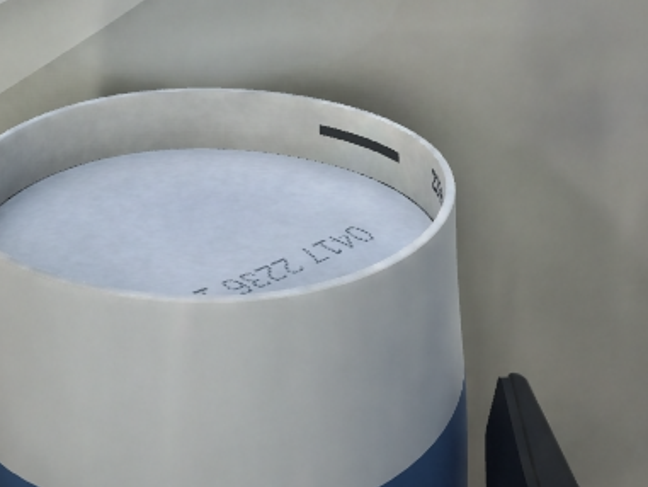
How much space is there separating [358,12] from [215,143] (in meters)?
0.027

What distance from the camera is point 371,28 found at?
0.532 ft

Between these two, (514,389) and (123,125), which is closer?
(514,389)

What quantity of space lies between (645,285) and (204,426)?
0.315 feet

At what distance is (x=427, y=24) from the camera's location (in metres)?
0.162

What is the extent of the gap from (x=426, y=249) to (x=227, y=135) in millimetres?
51

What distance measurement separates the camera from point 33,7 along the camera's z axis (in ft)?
0.512

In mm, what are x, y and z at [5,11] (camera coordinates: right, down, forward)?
(-43, -31, 156)

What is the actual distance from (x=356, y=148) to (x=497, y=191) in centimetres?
2.8

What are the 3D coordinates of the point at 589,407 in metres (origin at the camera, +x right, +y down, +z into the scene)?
(0.045, 0.028, 0.203)

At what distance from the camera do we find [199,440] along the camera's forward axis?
0.117 m

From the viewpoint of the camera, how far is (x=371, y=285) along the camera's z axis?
0.119 meters

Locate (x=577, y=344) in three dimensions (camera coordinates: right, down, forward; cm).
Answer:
(4.1, 1.6, 19.5)

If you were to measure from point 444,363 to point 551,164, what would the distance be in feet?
0.169

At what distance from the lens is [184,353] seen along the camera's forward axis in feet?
0.373

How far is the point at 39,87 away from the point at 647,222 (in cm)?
9.3

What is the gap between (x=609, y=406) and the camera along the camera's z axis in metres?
0.203

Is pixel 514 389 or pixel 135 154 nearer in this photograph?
pixel 514 389

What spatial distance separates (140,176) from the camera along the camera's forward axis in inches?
6.11

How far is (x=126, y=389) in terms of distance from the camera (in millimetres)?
116
